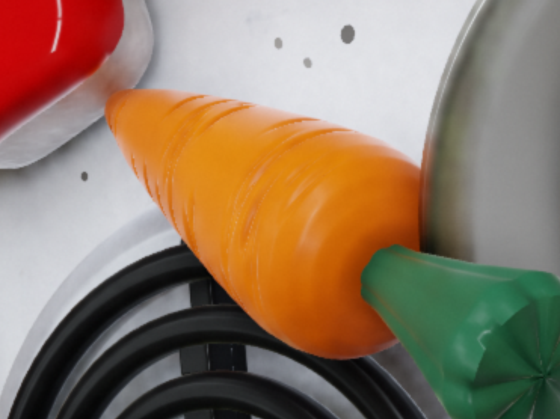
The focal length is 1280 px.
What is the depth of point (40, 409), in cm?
23.6
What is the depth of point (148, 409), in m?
0.216
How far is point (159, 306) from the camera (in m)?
0.232
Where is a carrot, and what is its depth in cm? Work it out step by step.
Pixel: (278, 199)
Opposite edges: (283, 341), (407, 155)
Span in pixels = sqrt((407 - 283)^2 + (341 - 155)^2) = 224 px
Real span ≈ 2.8 cm
Distance from the camera = focal length * real span / span in pixels = 1280 * 2.8 / 224 = 16.0 cm
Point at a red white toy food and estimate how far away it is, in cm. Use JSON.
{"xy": [9, 21], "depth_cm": 22.3}
